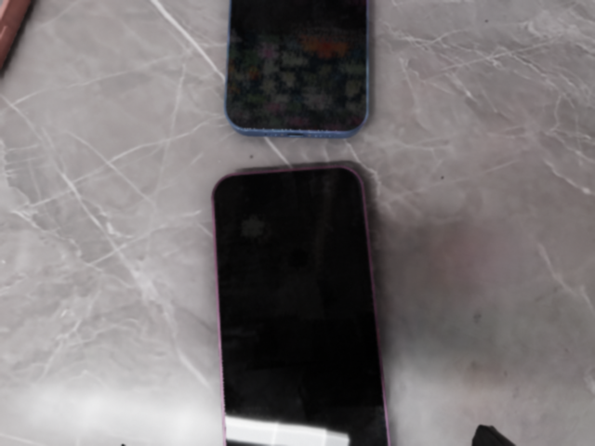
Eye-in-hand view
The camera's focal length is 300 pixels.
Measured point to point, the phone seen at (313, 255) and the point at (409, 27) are 135 millimetres apart.
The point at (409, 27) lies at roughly 164 millimetres from the camera.
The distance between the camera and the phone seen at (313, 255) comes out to 140 millimetres.
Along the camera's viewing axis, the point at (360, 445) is 131 millimetres out.
